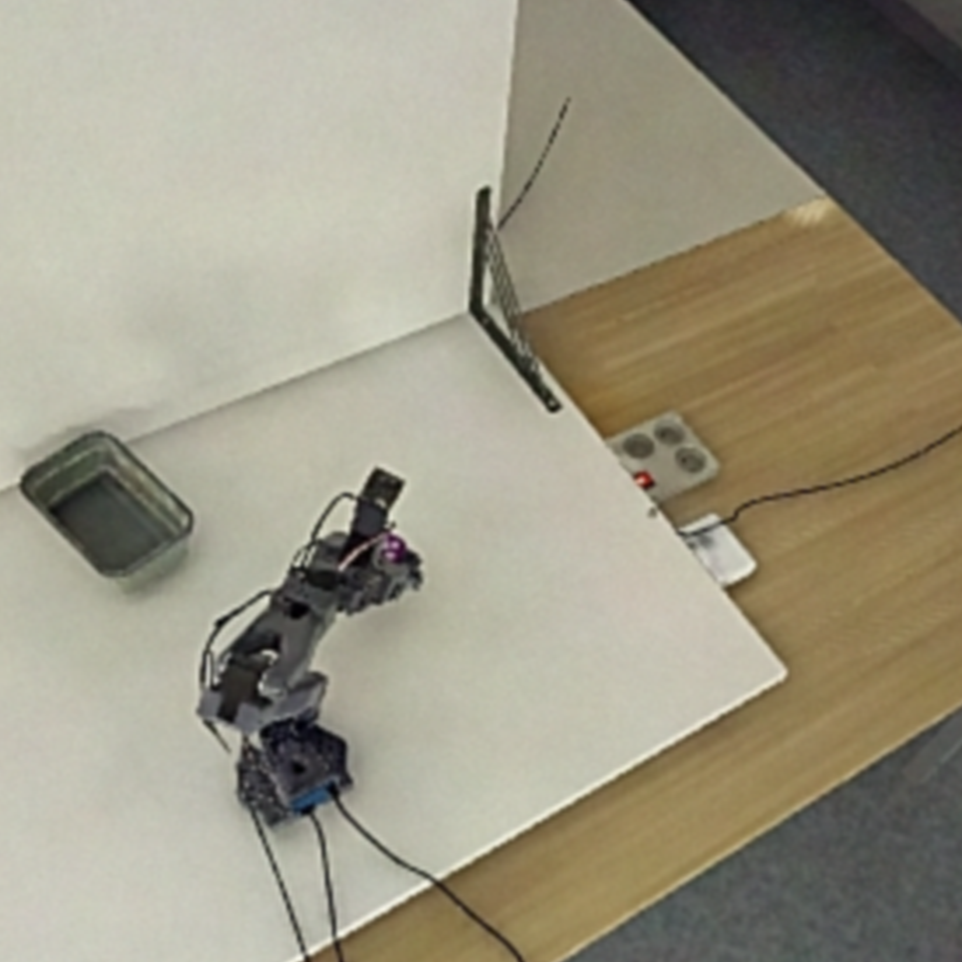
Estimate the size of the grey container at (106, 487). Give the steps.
Actual span: about 17.5 cm
Edges: (54, 451), (169, 566)
Span in the image = sqrt((169 - 54)^2 + (566 - 451)^2) = 163 px
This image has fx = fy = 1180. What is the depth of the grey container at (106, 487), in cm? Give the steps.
Distance from the camera = focal length * actual span / span in the image = 1180 * 17.5 / 163 = 126.7 cm
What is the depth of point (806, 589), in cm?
132.3
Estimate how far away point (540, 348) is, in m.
1.479
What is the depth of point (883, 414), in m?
1.479
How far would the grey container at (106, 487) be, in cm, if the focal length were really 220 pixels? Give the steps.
Distance from the camera = focal length * actual span / span in the image = 220 * 17.5 / 163 = 23.6 cm
